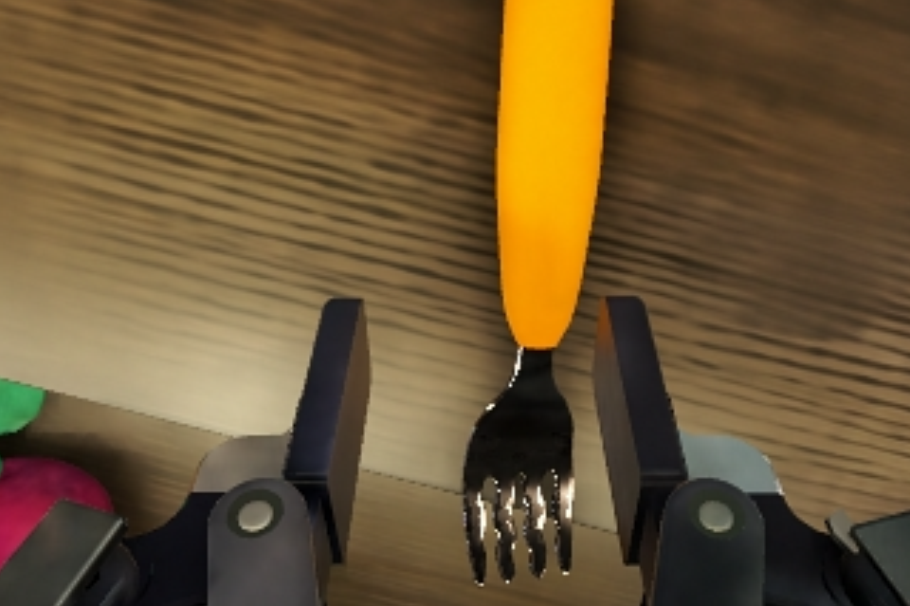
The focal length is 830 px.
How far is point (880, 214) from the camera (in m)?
0.178
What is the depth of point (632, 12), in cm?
16.9
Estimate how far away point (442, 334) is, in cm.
18.1
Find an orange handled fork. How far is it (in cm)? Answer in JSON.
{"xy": [538, 38], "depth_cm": 15.3}
